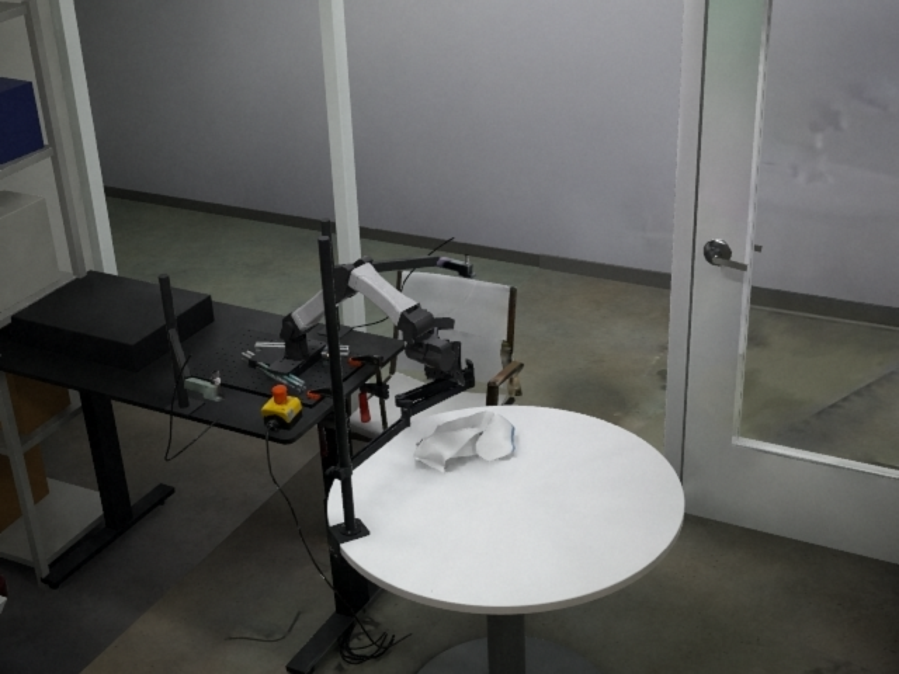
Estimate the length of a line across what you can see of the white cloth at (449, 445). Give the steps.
Physical size ≈ 29.0 cm
Edge pixels: (413, 454), (515, 429)
Size in pixels = √((515 - 413)² + (454 - 429)²) = 105 px
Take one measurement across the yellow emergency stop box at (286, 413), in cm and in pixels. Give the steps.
Physical size ≈ 10.6 cm
Edge pixels: (261, 413), (302, 413)
Size in pixels = 302 - 261 = 41 px
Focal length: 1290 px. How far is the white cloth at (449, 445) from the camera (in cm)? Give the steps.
Distance from the camera = focal length × physical size / size in pixels = 1290 × 29.0 / 105 = 356.3 cm
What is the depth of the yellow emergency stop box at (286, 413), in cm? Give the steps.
Distance from the camera = focal length × physical size / size in pixels = 1290 × 10.6 / 41 = 333.5 cm
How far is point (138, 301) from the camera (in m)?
3.863
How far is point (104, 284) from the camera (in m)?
3.985
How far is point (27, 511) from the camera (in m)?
4.001
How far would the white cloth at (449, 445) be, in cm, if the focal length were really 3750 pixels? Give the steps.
Distance from the camera = focal length × physical size / size in pixels = 3750 × 29.0 / 105 = 1035.7 cm
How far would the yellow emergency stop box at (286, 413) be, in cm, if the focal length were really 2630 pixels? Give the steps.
Distance from the camera = focal length × physical size / size in pixels = 2630 × 10.6 / 41 = 680.0 cm
